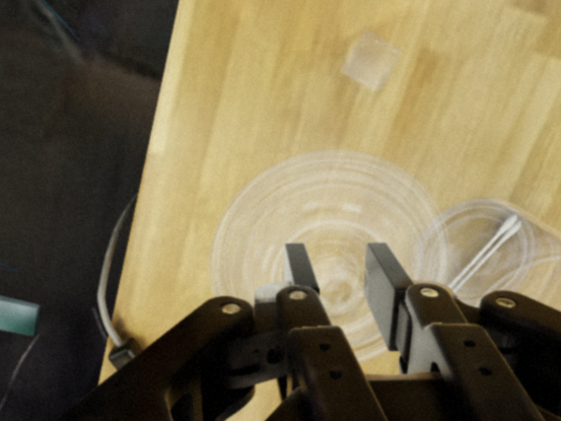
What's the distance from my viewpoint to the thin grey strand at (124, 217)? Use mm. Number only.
384
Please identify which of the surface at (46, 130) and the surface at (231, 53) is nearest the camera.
surface at (231, 53)
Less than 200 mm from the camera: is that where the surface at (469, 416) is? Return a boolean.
true
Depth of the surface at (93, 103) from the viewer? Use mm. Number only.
974
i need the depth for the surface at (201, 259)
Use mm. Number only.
318
